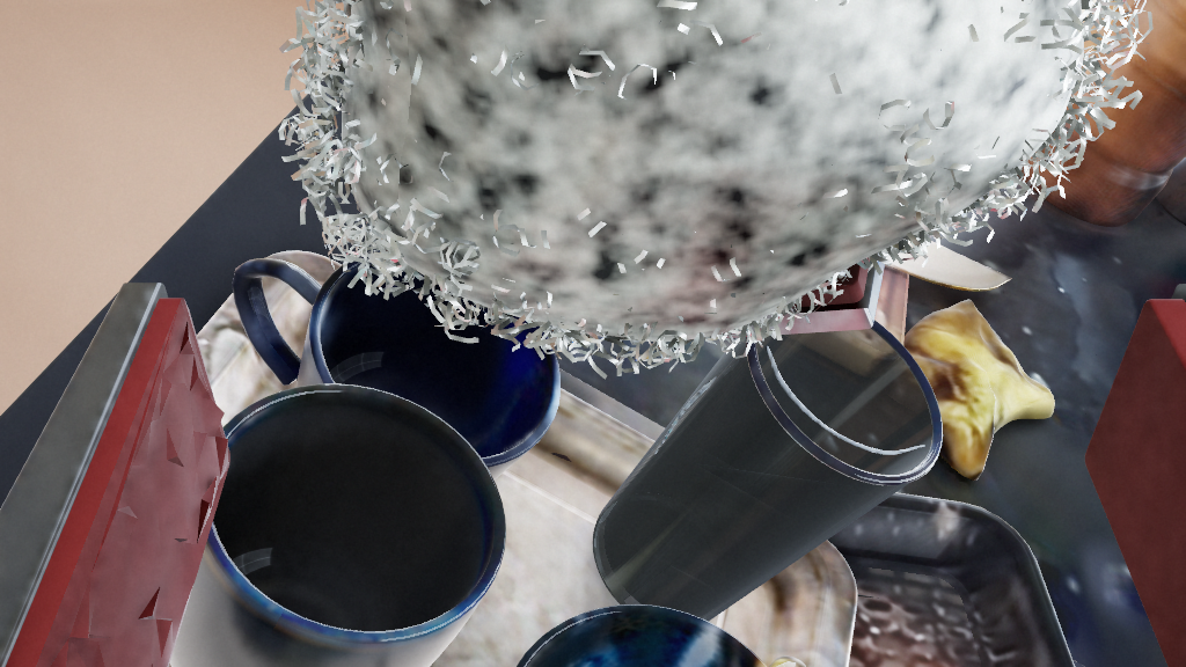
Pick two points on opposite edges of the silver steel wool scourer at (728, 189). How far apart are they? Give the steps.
Physical span ≈ 8.2 cm
Edge pixels: (304, 189), (1064, 189)
Span in pixels = 1064 − 304 = 760 px
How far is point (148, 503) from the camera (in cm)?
9.7
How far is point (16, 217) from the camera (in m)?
1.669
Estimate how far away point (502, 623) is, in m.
0.407
